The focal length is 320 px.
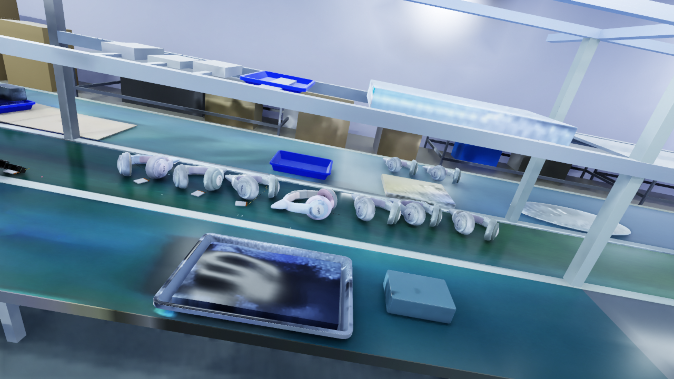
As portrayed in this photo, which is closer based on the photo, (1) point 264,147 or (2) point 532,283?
(2) point 532,283

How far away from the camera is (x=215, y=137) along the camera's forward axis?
5.932ft

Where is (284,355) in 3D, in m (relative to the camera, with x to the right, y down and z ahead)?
(-0.238, 0.752, 1.471)

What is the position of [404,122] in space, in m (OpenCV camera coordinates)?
(0.186, -0.183, 0.889)

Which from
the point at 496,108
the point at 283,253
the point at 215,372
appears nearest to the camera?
the point at 283,253

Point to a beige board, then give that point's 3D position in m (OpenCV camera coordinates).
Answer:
[37, 109], at (-1.534, -0.408, 1.658)

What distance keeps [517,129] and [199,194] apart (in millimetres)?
1070

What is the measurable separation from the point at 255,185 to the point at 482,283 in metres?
0.820

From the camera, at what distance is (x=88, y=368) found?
1262mm

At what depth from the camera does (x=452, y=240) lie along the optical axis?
48.01 inches

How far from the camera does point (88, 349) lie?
1.328 m

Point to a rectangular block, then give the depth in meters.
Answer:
(412,294), 0.806 meters

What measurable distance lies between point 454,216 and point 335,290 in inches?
28.33

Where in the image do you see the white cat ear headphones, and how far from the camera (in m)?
(158, 166), 1.194 m

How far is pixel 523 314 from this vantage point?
893mm

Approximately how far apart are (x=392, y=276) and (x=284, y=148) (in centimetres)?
118.5

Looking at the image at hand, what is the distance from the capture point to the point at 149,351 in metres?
1.368

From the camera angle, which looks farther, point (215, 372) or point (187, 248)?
point (215, 372)

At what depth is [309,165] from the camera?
1.666 metres

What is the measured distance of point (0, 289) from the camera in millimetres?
663
